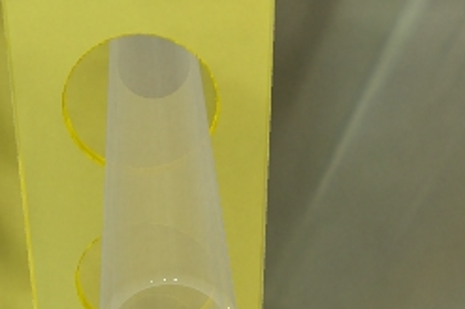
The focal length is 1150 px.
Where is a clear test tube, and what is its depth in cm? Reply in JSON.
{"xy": [151, 247], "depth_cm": 11.2}
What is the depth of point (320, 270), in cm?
29.1
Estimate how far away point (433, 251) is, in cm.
28.8
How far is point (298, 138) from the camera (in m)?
0.269
